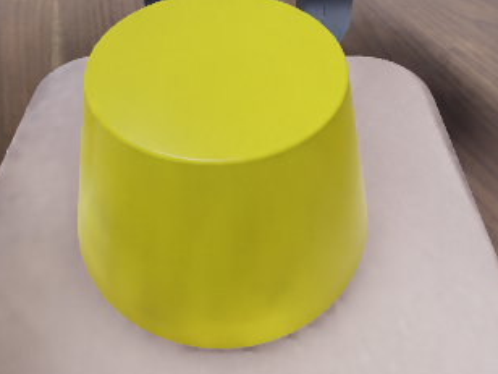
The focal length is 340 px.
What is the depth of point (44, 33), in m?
0.21
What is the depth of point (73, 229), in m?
0.06
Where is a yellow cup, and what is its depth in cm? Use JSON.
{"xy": [196, 146], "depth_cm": 3.3}
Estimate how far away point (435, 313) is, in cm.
5.5
